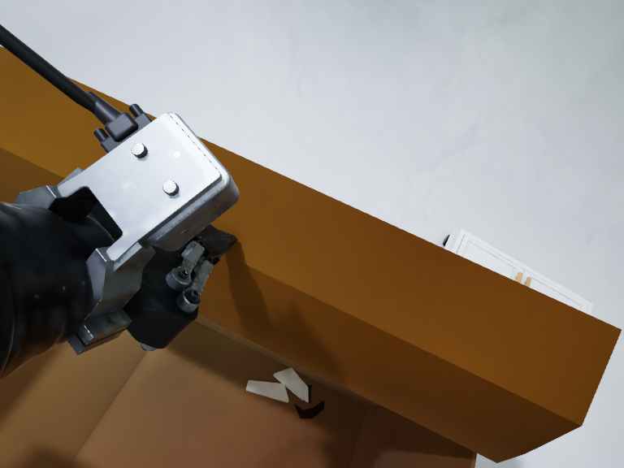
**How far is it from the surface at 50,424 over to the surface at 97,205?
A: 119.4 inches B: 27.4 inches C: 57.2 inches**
B

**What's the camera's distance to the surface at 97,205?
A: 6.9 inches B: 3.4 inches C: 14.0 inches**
A

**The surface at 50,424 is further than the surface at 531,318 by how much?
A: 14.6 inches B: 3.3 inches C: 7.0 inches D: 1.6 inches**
A

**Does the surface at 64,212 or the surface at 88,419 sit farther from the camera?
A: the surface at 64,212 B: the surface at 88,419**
B

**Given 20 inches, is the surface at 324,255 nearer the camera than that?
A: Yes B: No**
A

